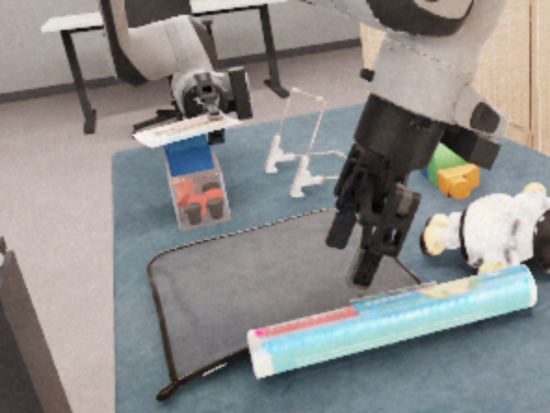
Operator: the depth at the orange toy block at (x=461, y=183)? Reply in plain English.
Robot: Roughly 88.9 cm from the viewpoint.
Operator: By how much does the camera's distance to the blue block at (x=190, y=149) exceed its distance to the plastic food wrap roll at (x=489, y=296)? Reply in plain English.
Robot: by 34.1 cm
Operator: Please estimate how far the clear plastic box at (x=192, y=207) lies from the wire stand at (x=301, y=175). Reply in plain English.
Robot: roughly 17.7 cm
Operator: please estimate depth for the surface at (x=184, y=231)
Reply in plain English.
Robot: Estimated at 96.4 cm.
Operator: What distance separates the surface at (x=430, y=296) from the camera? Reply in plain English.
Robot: It's 60.5 cm away.
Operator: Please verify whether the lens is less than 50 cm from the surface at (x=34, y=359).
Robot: no
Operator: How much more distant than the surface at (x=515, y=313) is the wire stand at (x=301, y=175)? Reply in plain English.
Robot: By about 38.2 cm.
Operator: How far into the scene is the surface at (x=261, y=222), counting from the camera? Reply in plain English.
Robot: The camera is 94.8 cm from the surface at (x=261, y=222).
